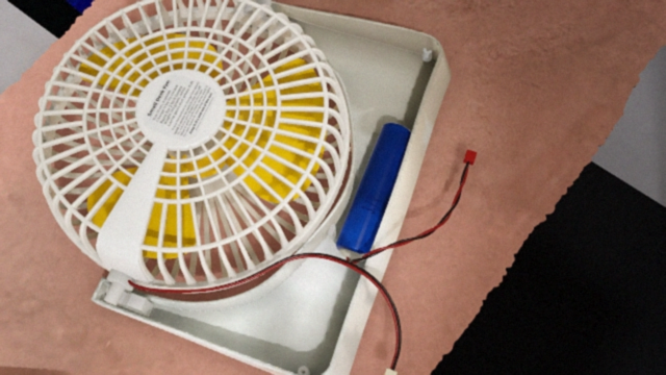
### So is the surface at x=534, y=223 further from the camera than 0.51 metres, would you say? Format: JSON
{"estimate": false}

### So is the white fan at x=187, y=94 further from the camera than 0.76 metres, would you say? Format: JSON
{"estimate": false}

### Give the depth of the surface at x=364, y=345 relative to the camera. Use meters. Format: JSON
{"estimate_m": 0.375}

